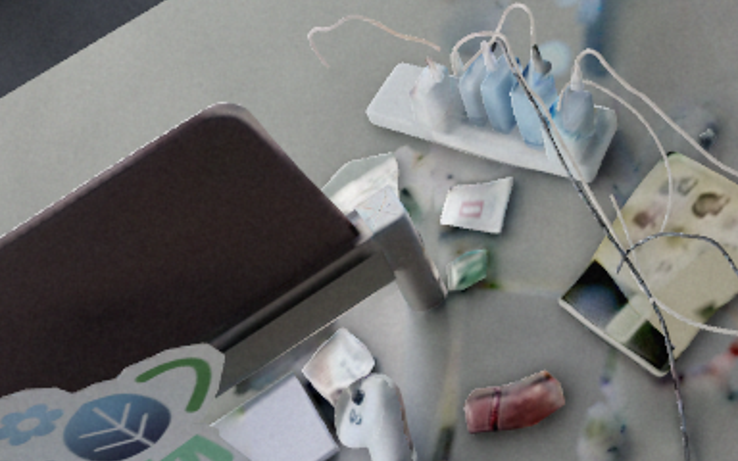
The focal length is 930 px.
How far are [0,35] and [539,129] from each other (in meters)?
1.221

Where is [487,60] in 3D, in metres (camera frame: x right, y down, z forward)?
(0.108, -0.154, 0.841)

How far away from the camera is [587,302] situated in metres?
0.794

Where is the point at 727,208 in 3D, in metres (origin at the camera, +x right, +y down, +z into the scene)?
(0.318, -0.020, 0.803)

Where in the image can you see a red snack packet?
(523, 404)

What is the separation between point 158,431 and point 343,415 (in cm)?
15.7

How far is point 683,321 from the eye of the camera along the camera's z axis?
75.7cm

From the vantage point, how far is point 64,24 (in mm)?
1694

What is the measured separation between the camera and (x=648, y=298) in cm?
74.7

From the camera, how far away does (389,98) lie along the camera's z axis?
0.978 meters

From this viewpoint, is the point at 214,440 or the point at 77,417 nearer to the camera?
the point at 77,417

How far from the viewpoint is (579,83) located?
2.632 ft

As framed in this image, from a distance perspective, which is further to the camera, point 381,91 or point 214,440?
point 381,91

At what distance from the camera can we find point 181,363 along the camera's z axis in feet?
2.177

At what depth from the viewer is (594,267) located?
31.91 inches

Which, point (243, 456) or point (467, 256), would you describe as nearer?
point (243, 456)

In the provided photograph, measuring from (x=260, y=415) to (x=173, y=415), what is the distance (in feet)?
0.456

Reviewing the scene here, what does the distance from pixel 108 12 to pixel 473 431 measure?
1.193 m

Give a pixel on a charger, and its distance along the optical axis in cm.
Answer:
(577, 120), 81.1 cm
